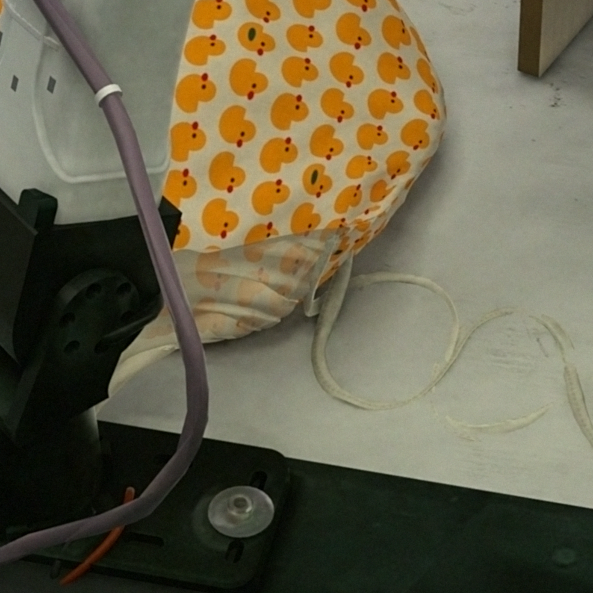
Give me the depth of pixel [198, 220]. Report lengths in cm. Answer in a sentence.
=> Its depth is about 88.7 cm.
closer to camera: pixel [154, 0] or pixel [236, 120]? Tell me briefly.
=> Going with pixel [154, 0].
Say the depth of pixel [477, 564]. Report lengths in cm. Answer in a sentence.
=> I'd estimate 79.9 cm.
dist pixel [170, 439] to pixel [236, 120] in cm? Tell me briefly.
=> Close to 15.4 cm.
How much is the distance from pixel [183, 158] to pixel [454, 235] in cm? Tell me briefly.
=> approx 13.2 cm
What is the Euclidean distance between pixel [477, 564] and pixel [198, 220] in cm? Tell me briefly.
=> About 19.5 cm, straight-line.
